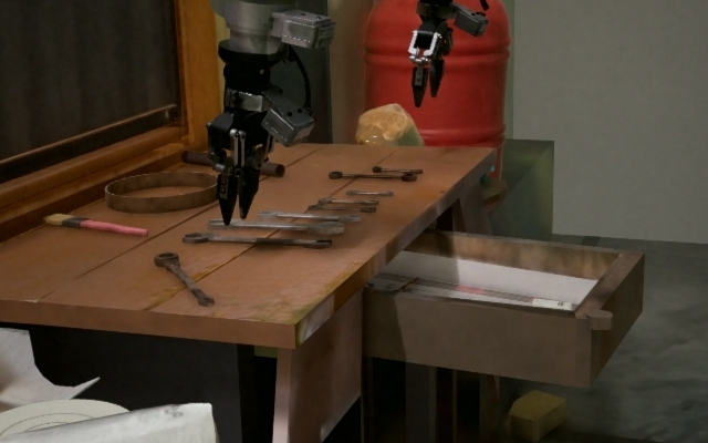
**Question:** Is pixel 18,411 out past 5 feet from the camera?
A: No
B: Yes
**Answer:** A

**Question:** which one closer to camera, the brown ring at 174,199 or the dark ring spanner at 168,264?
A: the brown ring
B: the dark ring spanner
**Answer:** B

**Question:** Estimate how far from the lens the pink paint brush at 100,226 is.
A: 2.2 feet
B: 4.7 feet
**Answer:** B

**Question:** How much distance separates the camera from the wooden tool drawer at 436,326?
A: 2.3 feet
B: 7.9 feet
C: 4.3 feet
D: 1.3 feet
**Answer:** C

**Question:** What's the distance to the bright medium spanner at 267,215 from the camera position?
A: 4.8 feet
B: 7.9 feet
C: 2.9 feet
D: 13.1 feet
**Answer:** A

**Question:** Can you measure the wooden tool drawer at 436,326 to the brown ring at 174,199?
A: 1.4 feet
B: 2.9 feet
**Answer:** A

